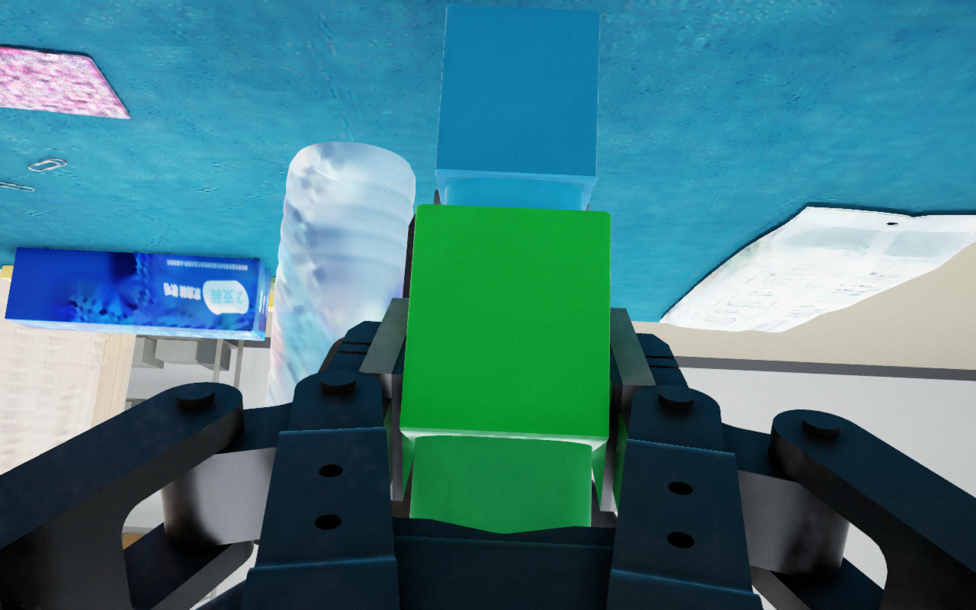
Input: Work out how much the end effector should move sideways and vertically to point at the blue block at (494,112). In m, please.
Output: Left by 0.003 m, then up by 0.044 m.
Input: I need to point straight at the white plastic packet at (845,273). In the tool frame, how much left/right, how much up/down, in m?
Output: Right by 0.214 m, then down by 0.097 m.
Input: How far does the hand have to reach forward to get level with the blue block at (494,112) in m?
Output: 0.020 m.
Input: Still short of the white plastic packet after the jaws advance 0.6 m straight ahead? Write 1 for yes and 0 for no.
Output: 0
